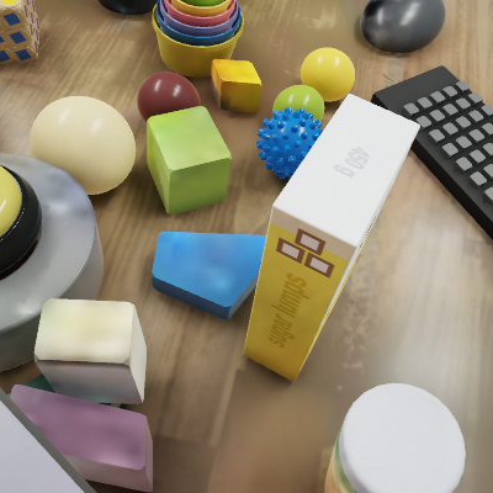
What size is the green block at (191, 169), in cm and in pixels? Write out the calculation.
Physical size ~ 7.6 cm
Edges: (176, 111), (201, 206)
Size in pixels = sqrt((201 - 176)**2 + (206 - 111)**2) = 98 px
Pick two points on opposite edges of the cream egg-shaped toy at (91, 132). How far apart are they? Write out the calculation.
Physical size ~ 5.8 cm
Edges: (64, 171), (110, 106)
Size in pixels = sqrt((110 - 64)**2 + (171 - 106)**2) = 80 px
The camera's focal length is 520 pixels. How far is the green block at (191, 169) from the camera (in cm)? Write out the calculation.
Depth = focal length * physical size / size in pixels = 520 * 7.6 / 98 = 40.3 cm
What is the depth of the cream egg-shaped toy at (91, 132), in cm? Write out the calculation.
Depth = focal length * physical size / size in pixels = 520 * 5.8 / 80 = 37.7 cm
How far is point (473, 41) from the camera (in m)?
0.59
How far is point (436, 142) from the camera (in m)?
0.47
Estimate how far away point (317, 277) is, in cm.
24.6
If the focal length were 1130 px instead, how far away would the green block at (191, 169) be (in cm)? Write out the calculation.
Depth = focal length * physical size / size in pixels = 1130 * 7.6 / 98 = 87.6 cm
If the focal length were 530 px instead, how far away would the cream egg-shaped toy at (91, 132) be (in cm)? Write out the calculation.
Depth = focal length * physical size / size in pixels = 530 * 5.8 / 80 = 38.4 cm
